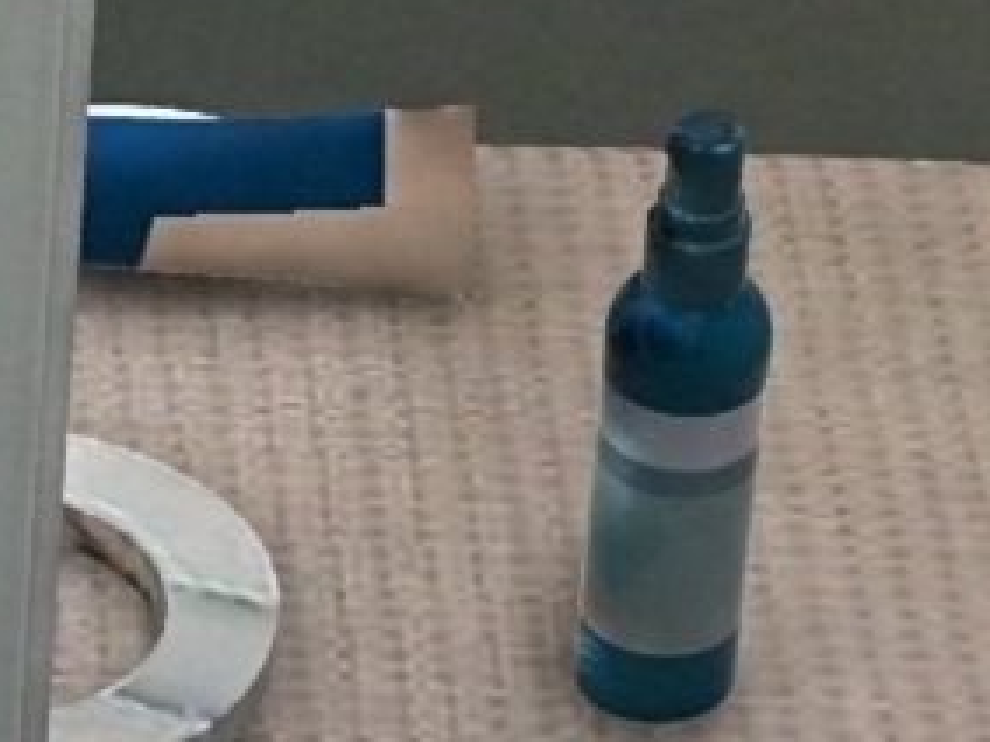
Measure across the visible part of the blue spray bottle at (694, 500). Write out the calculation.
Real size ≈ 3.9 cm
Edge pixels: (588, 490), (755, 506)
Size in pixels = √((755 − 588)² + (506 − 490)²) = 168 px
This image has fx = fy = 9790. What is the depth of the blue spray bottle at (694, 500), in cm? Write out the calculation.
Depth = focal length × real size / size in pixels = 9790 × 3.9 / 168 = 227.3 cm
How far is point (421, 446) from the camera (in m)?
2.357
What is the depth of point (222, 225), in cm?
238.7
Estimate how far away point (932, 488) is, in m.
2.362
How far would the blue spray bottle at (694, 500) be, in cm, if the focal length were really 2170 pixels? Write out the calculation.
Depth = focal length × real size / size in pixels = 2170 × 3.9 / 168 = 50.4 cm
